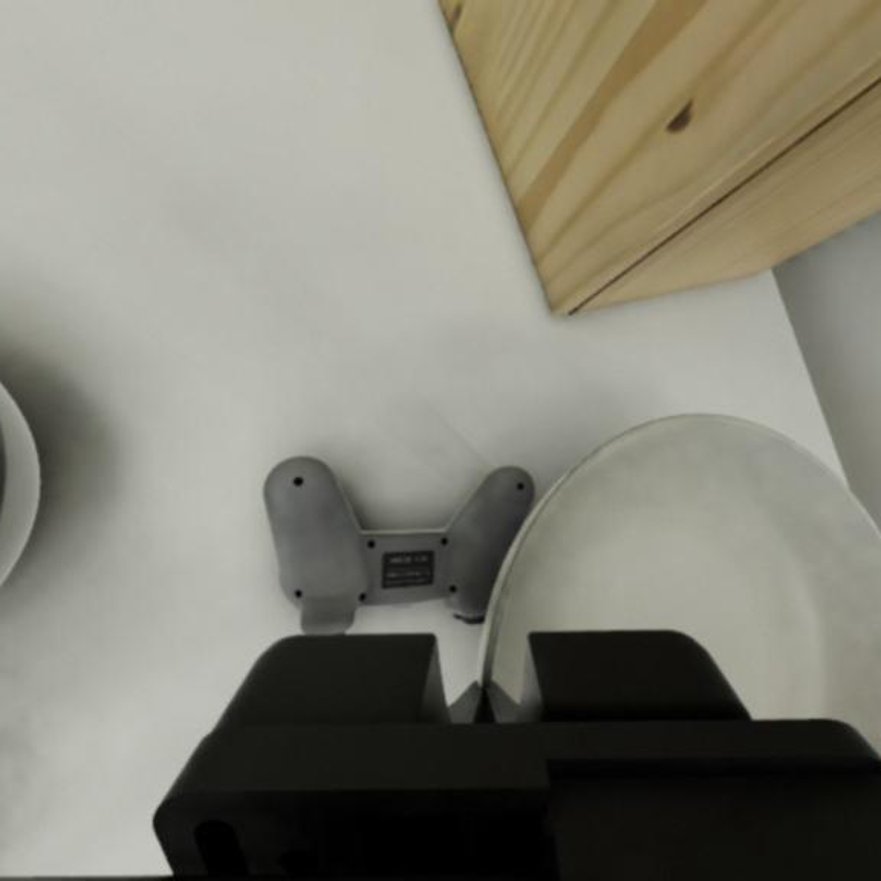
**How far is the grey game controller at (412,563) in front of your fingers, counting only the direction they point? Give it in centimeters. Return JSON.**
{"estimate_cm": 8.4}

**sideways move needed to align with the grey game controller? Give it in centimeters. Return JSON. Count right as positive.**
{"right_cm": -3.9}

